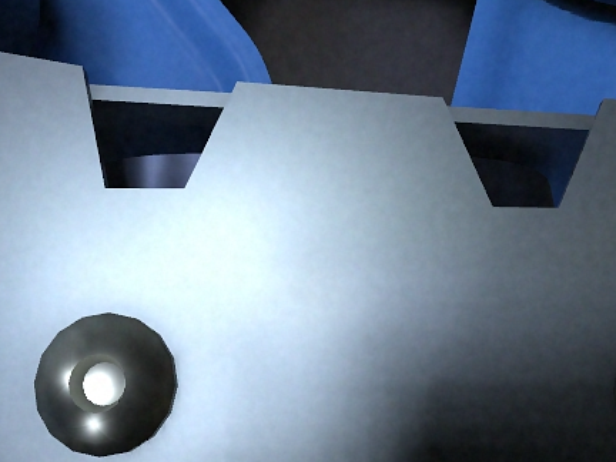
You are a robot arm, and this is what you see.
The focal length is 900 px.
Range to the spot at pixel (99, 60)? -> About 130 mm.
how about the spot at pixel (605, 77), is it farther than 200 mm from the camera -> No.
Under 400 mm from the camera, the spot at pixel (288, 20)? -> Yes.
